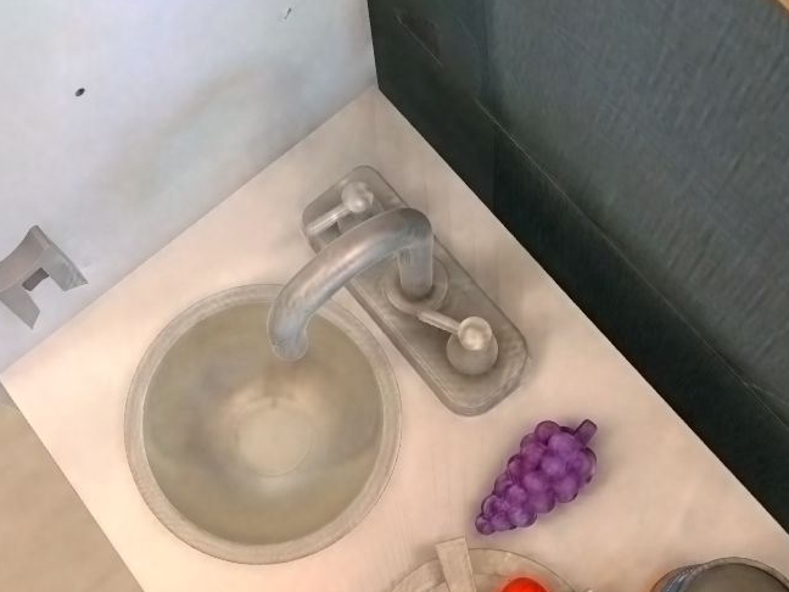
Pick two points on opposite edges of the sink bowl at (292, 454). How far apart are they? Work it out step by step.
True size ≈ 16.2 cm
Edge pixels: (263, 283), (263, 565)
Size in the image = 565 − 283 = 282 px
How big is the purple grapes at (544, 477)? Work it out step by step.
True size ≈ 7.0 cm
Edge pixels: (510, 529), (582, 421)
Size in the image = √((582 − 510)² + (529 − 421)²) = 130 px
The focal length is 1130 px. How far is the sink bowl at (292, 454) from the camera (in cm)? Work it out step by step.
Depth = focal length × true size / size in the image = 1130 × 16.2 / 282 = 64.9 cm
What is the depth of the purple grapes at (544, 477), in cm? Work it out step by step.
Depth = focal length × true size / size in the image = 1130 × 7.0 / 130 = 60.8 cm
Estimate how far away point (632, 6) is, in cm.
45.9
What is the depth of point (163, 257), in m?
0.689
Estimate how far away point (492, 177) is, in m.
0.873
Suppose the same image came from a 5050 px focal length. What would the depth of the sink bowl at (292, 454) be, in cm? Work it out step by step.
Depth = focal length × true size / size in the image = 5050 × 16.2 / 282 = 290.1 cm
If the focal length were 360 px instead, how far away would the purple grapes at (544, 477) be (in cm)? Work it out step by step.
Depth = focal length × true size / size in the image = 360 × 7.0 / 130 = 19.4 cm
